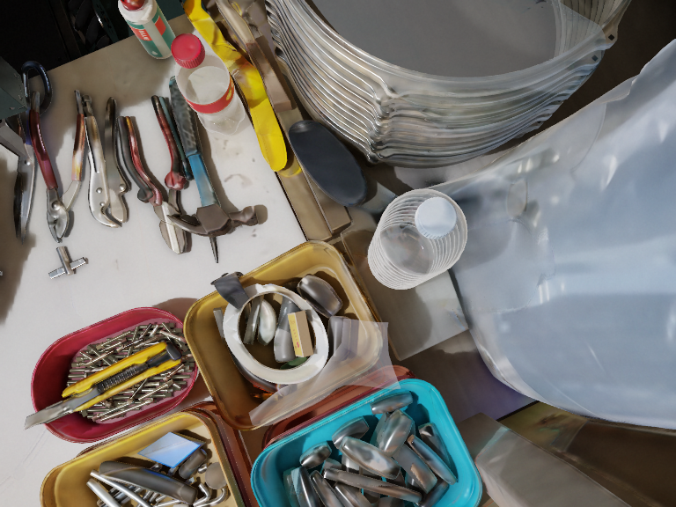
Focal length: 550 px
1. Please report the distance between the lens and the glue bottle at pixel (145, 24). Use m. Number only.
0.651
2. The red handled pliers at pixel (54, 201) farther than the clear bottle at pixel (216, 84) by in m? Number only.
0.112
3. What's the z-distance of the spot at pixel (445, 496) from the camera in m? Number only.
0.568
